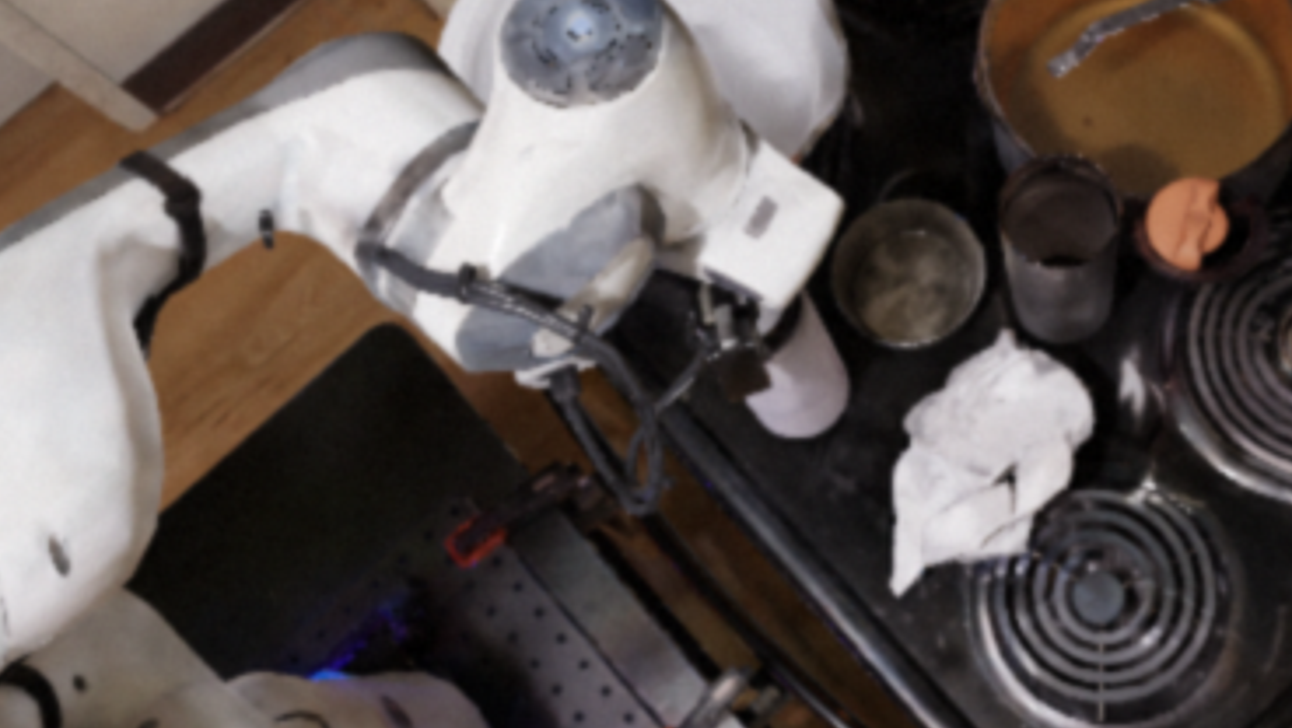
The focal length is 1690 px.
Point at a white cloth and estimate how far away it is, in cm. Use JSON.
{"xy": [1038, 411], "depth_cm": 112.0}
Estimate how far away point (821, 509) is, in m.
1.207
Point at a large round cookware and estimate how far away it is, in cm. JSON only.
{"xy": [1143, 71], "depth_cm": 111.9}
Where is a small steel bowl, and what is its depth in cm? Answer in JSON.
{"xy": [936, 271], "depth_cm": 125.3}
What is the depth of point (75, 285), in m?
0.619
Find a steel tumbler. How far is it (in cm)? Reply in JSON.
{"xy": [1073, 250], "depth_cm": 122.2}
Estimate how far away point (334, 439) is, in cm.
130.0
